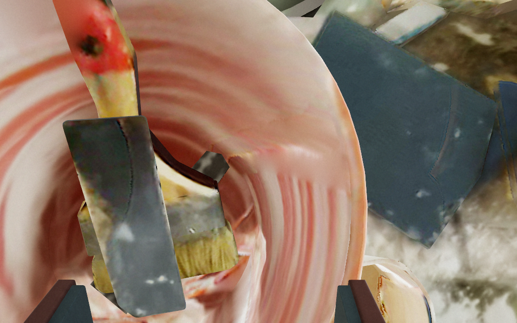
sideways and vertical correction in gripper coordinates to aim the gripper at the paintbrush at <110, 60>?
The gripper should go 7 centimetres to the left and 4 centimetres up.
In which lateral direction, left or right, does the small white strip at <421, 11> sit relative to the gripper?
My answer: right.
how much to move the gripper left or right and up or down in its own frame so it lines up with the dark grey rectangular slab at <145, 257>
The sideways and vertical offset from the gripper's axis to the dark grey rectangular slab at <145, 257> is 6 centimetres to the left and 9 centimetres down.
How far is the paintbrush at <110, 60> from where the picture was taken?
21 centimetres, roughly.
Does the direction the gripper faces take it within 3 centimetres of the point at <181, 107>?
no
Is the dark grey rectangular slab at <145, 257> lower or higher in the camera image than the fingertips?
The dark grey rectangular slab at <145, 257> is higher in the camera image.
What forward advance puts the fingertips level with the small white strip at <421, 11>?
It's 30 centimetres.
